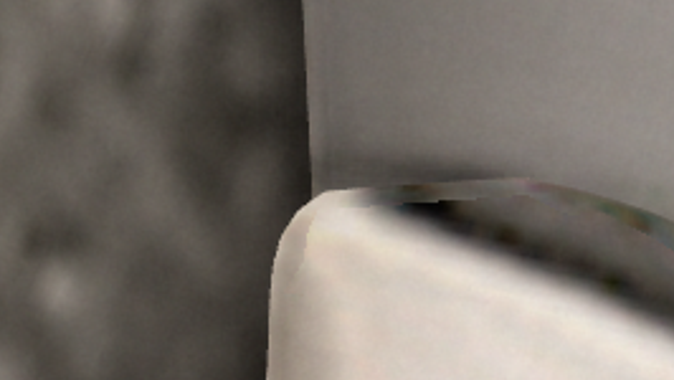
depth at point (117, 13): 13.5 centimetres
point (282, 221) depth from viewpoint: 13.3 centimetres
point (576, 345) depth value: 11.2 centimetres
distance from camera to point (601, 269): 11.2 centimetres
